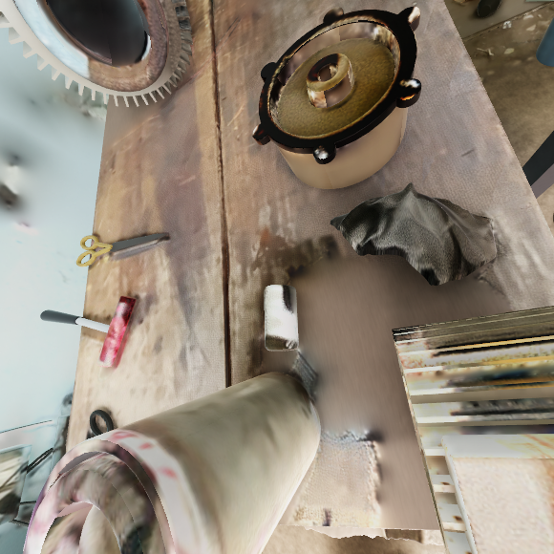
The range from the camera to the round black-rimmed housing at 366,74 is 267 mm.
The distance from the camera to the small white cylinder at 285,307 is 297 mm.
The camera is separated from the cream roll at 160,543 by 112 mm.
